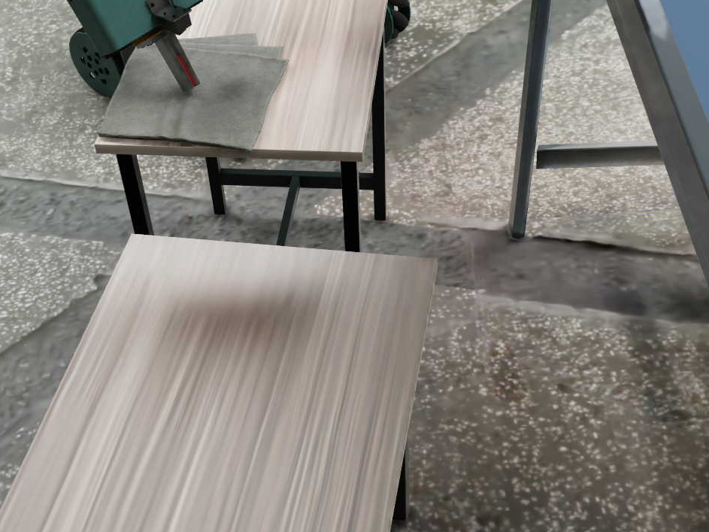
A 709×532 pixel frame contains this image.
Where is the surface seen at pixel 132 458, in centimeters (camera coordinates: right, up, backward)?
(-18.9, -16.4, -91.4)

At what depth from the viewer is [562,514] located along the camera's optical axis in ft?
4.458

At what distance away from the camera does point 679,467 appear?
1402 millimetres

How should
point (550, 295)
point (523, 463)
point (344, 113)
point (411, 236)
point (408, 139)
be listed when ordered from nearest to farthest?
point (344, 113) < point (523, 463) < point (550, 295) < point (411, 236) < point (408, 139)

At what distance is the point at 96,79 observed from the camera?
2.009 m

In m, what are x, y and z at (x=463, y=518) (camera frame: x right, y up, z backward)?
(0.137, -0.317, -1.359)

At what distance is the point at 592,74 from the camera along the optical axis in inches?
79.59

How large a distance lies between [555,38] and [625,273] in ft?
2.126

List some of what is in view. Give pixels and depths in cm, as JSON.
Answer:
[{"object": "light wooden stool", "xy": [338, 5], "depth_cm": 141.3}]

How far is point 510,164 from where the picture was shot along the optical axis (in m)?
1.848

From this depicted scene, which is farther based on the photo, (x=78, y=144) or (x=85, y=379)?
(x=78, y=144)

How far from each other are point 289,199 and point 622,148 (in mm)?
504

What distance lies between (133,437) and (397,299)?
0.280m

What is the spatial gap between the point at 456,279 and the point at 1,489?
2.366 ft

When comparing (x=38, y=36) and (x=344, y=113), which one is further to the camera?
(x=38, y=36)

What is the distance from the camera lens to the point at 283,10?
1411 millimetres

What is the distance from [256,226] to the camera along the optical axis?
176.4 centimetres

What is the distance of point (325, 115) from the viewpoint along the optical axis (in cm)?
124.4
